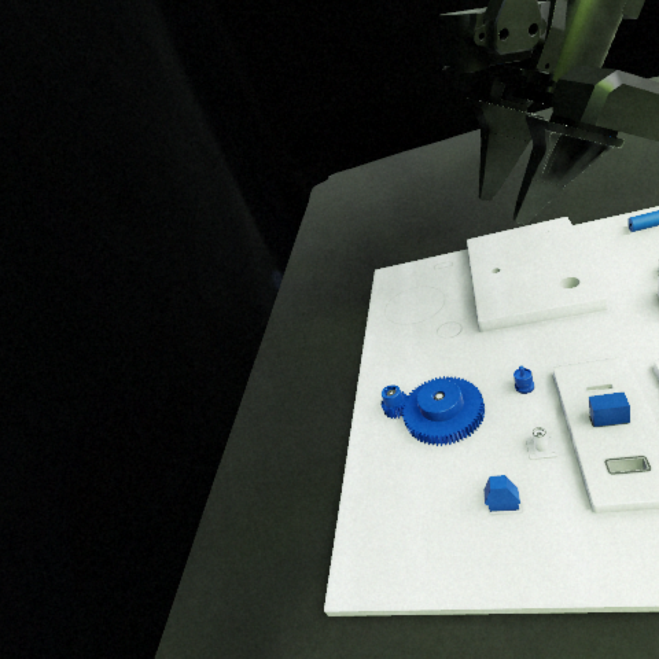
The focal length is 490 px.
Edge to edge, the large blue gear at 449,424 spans 61 mm.
